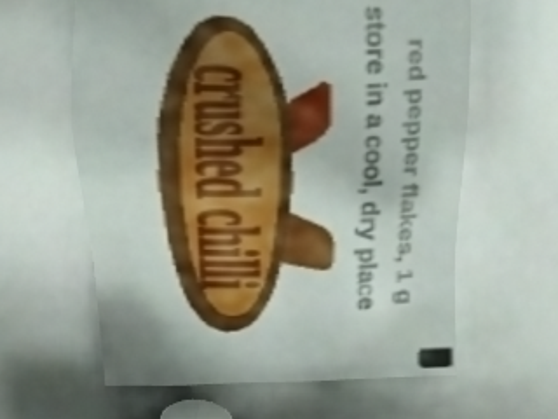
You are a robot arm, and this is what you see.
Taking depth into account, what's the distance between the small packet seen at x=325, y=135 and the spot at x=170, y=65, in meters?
About 0.022 meters.
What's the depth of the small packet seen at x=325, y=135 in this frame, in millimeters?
About 172 millimeters.
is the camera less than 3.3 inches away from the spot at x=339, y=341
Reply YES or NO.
NO.
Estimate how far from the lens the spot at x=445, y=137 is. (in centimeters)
About 17.4 centimeters.
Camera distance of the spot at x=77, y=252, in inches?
About 7.2 inches.
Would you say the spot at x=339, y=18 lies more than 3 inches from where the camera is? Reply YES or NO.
YES.
